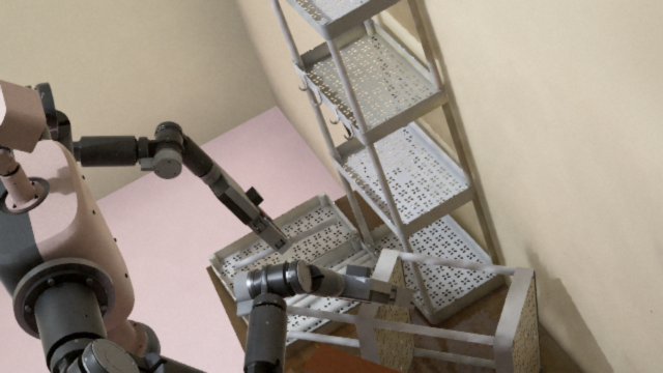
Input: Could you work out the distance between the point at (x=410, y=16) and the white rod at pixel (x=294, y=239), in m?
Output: 0.7 m
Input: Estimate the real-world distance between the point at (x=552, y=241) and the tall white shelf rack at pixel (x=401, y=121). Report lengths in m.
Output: 0.4 m
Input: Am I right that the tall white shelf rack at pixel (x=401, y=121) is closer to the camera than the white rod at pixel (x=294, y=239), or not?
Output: Yep
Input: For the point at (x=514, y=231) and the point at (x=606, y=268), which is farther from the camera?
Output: The point at (x=514, y=231)
